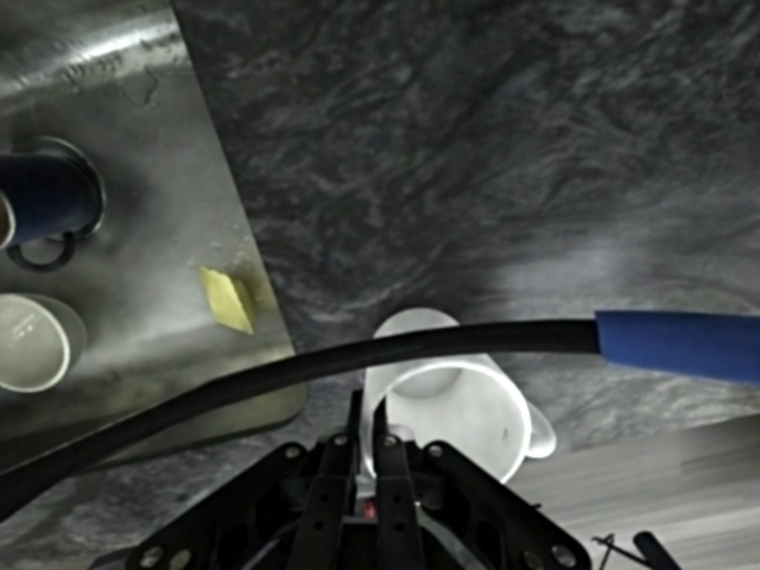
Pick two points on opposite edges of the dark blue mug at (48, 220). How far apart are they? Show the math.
Real size: about 12.9 cm
Opposite edges: (48, 154), (48, 272)
Apparent size = 272 - 154 = 118 px
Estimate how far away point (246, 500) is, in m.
0.107
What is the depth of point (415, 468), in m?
0.125
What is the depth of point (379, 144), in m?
0.224
